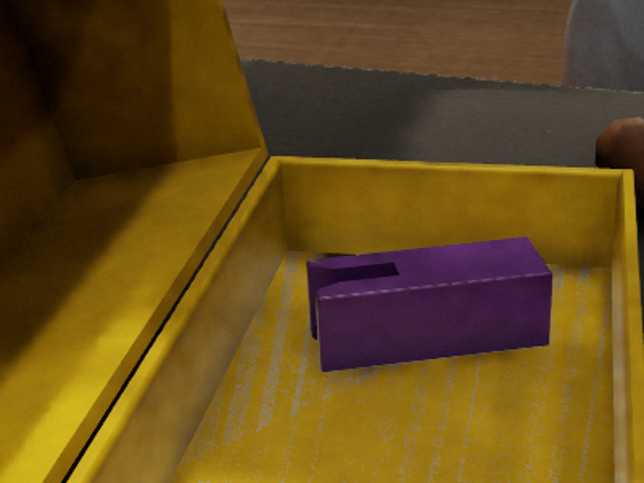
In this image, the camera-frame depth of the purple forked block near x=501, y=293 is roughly twenty-one centimetres.
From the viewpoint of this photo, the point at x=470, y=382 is twenty-one centimetres away.
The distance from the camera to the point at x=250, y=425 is twenty centimetres.
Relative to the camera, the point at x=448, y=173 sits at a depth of twenty-four centimetres.
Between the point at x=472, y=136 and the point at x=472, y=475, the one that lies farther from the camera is the point at x=472, y=136.
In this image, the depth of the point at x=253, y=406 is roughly twenty centimetres.
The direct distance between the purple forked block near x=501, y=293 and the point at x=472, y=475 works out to four centimetres.
